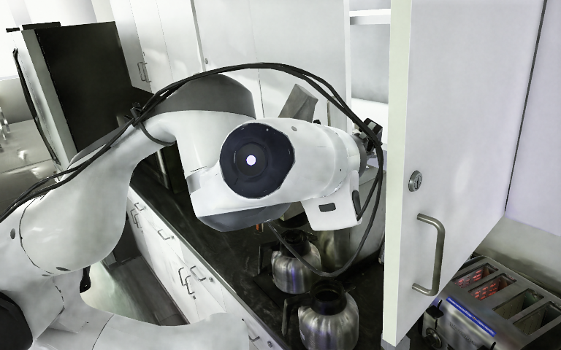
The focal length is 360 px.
Check whether the distance from the camera to the silver coffee pot at (323, 329) is below 30 inches. Return a boolean.
False

Check whether the distance from the camera to the spot at pixel (478, 36) is below 24 inches. Return a boolean.
True

Check whether the distance from the camera to the spot at pixel (512, 195) is below 60 inches. Return a boolean.
True

Check whether the distance from the camera to the spot at pixel (387, 37) is below 30 inches. Return a boolean.
False

